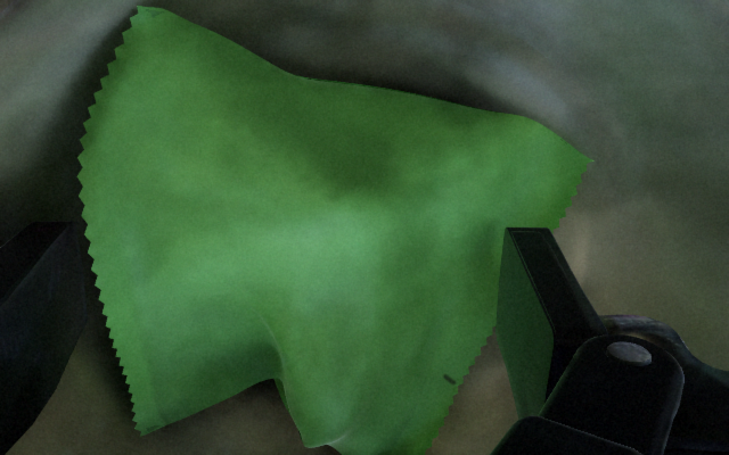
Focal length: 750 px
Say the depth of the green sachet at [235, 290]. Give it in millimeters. 138 millimeters.
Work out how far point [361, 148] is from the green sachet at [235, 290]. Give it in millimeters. 35 millimeters.
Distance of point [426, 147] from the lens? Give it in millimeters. 136 millimeters.
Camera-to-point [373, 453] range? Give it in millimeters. 173 millimeters.
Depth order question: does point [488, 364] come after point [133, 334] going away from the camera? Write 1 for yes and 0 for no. 1
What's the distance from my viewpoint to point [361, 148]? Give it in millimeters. 129 millimeters.
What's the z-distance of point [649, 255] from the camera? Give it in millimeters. 148 millimeters.
